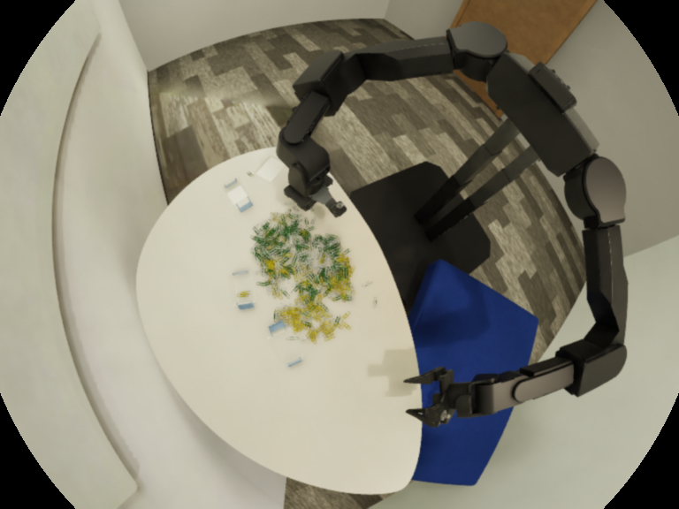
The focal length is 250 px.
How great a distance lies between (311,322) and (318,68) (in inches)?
23.59

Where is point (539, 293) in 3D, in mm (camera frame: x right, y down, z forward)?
(1458, 286, 1421)

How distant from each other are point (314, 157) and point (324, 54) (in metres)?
0.321

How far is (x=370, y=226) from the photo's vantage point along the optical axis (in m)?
1.075

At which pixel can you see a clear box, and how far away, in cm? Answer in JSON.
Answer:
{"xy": [292, 356], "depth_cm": 55.9}

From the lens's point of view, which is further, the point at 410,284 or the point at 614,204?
the point at 410,284

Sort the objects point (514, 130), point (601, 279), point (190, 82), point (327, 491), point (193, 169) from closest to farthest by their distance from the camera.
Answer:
point (601, 279) < point (514, 130) < point (327, 491) < point (193, 169) < point (190, 82)

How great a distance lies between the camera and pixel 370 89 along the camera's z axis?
1697 millimetres

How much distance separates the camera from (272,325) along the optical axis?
552 millimetres

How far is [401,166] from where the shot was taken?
150.2 cm

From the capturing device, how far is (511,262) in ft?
4.735

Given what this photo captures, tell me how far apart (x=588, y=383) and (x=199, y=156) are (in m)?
1.916

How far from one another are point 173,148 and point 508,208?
7.870 ft

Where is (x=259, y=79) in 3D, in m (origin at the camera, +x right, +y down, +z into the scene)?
(-0.628, -1.378, 1.583)

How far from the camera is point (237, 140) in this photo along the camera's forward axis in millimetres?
1390

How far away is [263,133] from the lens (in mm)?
1428

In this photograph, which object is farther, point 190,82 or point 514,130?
point 190,82

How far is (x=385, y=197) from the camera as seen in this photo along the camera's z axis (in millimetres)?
1128
